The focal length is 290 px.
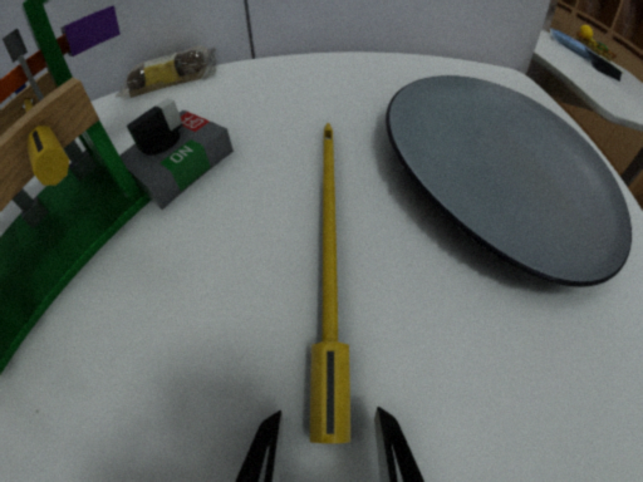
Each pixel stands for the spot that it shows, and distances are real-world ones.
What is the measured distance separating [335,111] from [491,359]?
216mm

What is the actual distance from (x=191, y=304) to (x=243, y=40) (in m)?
0.31

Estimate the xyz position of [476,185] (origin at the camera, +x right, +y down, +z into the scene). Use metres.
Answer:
(0.105, -0.038, 0.177)

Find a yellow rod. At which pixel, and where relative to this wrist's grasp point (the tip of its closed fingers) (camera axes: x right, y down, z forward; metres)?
(332, 357), offset (0.001, -0.019, 0.014)

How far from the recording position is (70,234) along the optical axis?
15.6 centimetres

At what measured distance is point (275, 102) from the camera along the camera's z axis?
24.3cm

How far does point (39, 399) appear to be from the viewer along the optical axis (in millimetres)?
100

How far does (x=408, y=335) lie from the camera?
13.2 centimetres

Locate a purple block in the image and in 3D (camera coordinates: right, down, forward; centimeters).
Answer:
[94,35], at (-15.2, -13.8, 12.0)

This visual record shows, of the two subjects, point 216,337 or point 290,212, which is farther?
point 290,212

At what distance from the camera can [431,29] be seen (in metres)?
0.29

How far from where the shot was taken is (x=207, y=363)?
0.409 feet

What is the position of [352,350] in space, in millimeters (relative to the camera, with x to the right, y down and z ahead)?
(14, 51, 129)

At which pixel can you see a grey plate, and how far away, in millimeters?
(448, 127), 212 millimeters

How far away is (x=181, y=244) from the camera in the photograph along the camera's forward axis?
0.16m

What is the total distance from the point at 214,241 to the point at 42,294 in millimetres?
133

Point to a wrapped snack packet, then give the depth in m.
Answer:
(161, 74), 0.264 m

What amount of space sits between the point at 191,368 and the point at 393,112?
0.678ft

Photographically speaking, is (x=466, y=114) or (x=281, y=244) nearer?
(x=281, y=244)

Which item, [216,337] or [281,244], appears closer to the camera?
[216,337]

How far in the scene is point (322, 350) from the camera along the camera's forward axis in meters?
0.11
